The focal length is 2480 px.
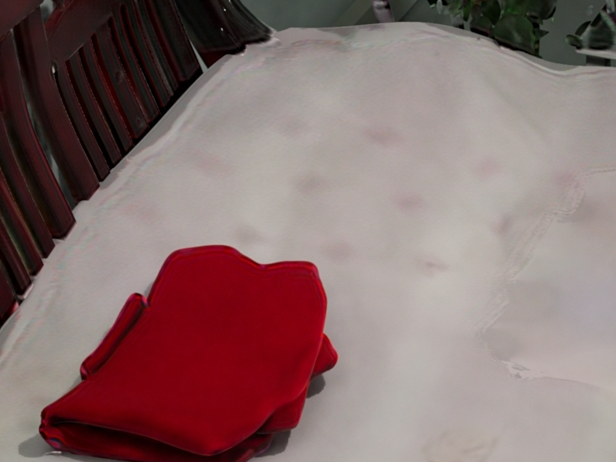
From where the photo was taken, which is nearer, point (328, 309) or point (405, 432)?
point (405, 432)

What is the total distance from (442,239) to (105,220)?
1.709 feet

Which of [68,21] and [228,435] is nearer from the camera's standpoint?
[228,435]

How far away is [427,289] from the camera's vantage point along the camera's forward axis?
3.609 metres

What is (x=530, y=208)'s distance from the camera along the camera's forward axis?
12.362ft

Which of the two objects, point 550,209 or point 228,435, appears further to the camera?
point 550,209

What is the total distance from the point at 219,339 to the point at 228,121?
0.702m

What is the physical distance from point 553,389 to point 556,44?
206.5 centimetres

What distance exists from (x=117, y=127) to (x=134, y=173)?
0.093 meters

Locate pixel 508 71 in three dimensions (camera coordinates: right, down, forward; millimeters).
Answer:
(330, -263, 4070)

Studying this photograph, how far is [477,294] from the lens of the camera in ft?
11.789

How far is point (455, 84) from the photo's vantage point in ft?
13.168

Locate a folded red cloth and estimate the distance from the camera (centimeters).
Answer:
(245, 318), 344.0 centimeters

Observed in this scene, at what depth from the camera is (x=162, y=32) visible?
412.0 centimetres

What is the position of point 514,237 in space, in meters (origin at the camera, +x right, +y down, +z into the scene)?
(0.309, 0.010, 3.710)

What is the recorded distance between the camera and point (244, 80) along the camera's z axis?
4123 mm

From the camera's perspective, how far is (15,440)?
11.034 feet

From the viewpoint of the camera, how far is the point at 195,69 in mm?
4172
